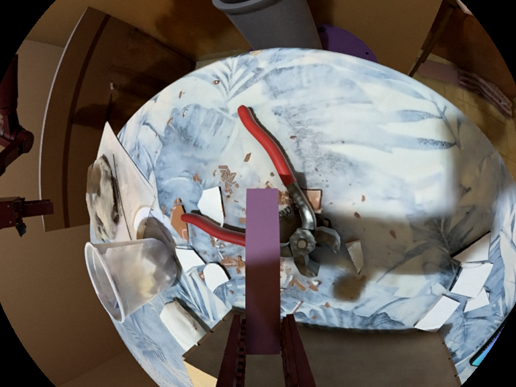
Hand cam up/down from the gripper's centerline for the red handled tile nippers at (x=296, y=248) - Up.
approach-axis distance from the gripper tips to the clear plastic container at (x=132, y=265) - 9.7 cm.
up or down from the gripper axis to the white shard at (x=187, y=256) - Down.
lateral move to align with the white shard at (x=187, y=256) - 10.1 cm to the left.
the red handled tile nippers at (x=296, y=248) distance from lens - 16.6 cm.
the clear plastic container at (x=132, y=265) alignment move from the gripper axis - 15.8 cm to the left, then 2.8 cm down.
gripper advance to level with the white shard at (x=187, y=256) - 15.0 cm.
